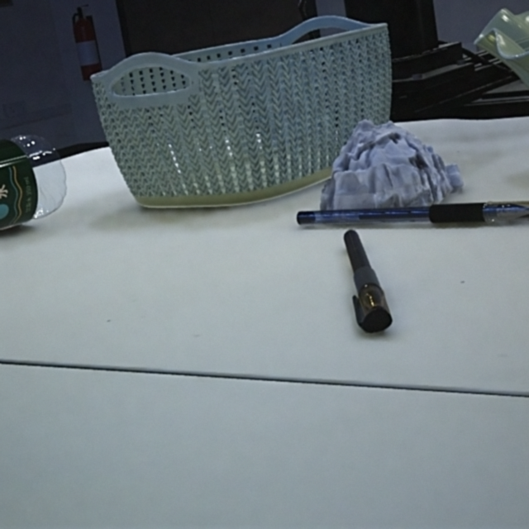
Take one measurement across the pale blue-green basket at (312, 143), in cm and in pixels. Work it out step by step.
True size ≈ 20.6 cm
Edge pixels: (109, 146), (390, 88)
Apparent size = √((390 - 109)² + (146 - 88)²) = 287 px
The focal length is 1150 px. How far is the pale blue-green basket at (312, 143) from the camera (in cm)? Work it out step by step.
Distance = focal length · true size / apparent size = 1150 · 20.6 / 287 = 82.5 cm
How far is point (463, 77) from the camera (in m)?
1.17
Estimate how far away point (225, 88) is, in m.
0.71
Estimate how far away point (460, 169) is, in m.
0.74
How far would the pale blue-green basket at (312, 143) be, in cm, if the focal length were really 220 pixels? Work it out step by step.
Distance = focal length · true size / apparent size = 220 · 20.6 / 287 = 15.8 cm
